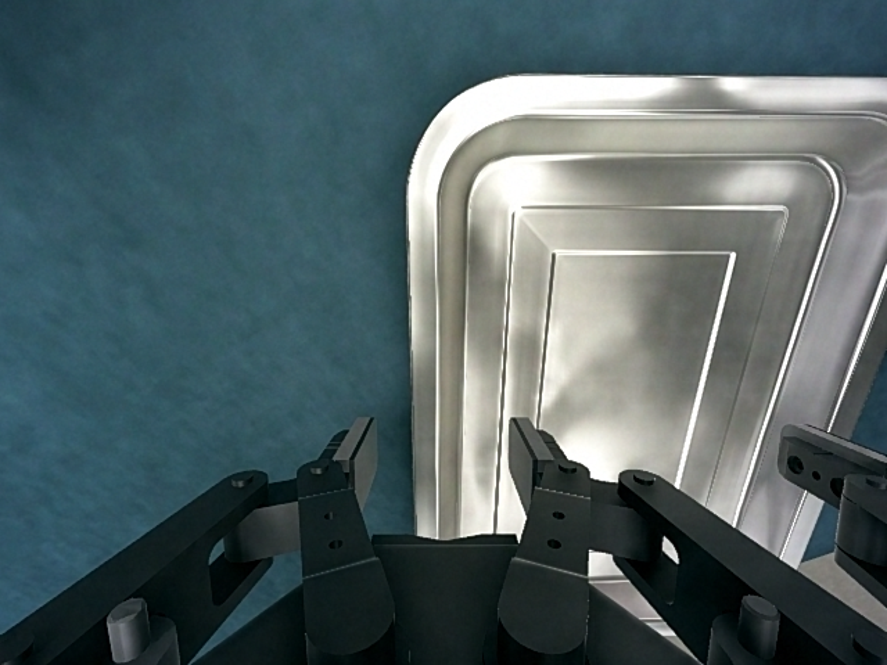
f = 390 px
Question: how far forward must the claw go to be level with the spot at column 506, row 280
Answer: 2.2 cm

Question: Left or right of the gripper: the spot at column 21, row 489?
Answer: left

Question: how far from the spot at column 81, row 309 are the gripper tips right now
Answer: 16.3 cm

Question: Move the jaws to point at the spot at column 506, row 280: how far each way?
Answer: 2.6 cm to the right, 6.2 cm up

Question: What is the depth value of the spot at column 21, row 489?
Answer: 19.6 cm

